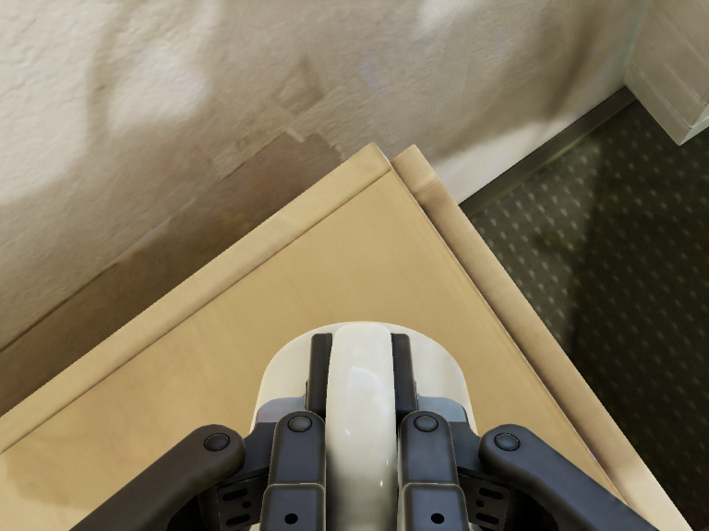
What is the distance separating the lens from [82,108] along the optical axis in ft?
1.075

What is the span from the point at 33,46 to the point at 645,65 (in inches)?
27.41

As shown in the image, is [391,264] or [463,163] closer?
[391,264]

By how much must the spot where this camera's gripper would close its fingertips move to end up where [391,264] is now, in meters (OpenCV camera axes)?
(0.018, -0.030, 0.132)

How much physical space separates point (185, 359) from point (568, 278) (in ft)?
2.553

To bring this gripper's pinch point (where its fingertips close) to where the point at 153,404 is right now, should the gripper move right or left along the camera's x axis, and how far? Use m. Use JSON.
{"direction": "left", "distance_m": 0.119}

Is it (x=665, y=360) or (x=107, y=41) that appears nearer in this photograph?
(x=107, y=41)

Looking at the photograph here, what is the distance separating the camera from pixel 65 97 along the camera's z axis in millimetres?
314

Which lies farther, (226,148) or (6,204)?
(226,148)

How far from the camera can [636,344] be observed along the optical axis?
3.084ft

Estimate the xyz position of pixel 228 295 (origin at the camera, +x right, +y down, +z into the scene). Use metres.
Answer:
(-0.072, 0.017, 0.342)

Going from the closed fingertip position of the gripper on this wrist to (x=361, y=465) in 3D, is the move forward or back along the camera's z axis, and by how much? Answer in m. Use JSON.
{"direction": "back", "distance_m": 0.054}

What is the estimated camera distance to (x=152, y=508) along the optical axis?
0.117 meters

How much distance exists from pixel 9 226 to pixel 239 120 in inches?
6.43

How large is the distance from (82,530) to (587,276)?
962 millimetres

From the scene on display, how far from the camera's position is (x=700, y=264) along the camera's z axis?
3.041 ft

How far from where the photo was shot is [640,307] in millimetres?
944

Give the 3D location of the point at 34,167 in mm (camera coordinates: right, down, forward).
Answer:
(-186, -57, 346)

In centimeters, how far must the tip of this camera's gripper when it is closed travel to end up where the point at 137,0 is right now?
21.7

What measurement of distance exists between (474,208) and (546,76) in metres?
0.348

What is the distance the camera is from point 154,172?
1.364ft

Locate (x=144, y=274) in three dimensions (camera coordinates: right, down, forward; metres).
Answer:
(-0.190, 0.008, 0.539)

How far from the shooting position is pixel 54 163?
0.352 metres

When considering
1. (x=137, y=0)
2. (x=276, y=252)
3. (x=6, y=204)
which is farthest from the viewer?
(x=6, y=204)

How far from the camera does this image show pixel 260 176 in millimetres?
504

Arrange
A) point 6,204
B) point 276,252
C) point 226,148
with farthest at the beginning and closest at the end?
point 226,148, point 6,204, point 276,252

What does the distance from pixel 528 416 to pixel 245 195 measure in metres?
0.321
